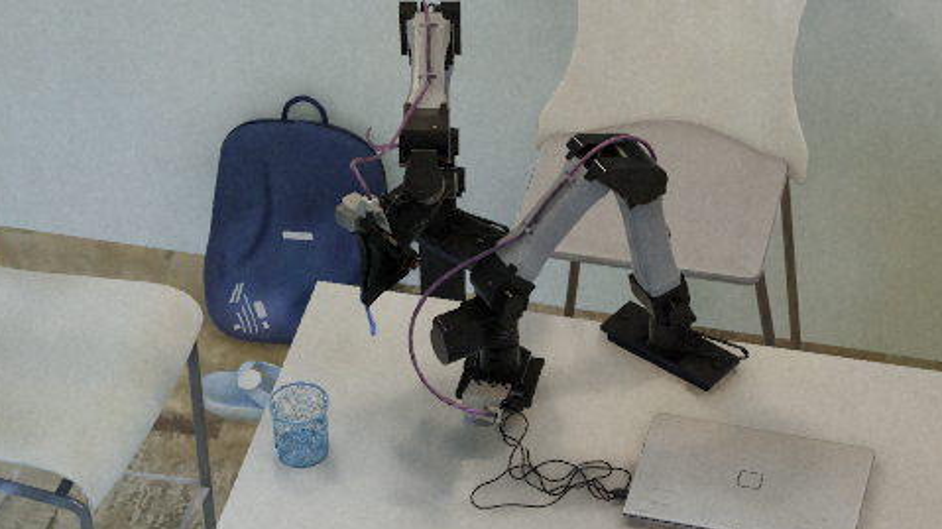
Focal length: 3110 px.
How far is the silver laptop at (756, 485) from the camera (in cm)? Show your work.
Actual span ≈ 32.5 cm
Opposite edges: (639, 464), (863, 504)
Span in pixels = sqrt((863 - 639)^2 + (504 - 464)^2) = 228 px
Depth = focal length * actual span / span in pixels = 3110 * 32.5 / 228 = 443.3 cm
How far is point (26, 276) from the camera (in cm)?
540.3
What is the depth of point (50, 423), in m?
5.118
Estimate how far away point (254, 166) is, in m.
6.213
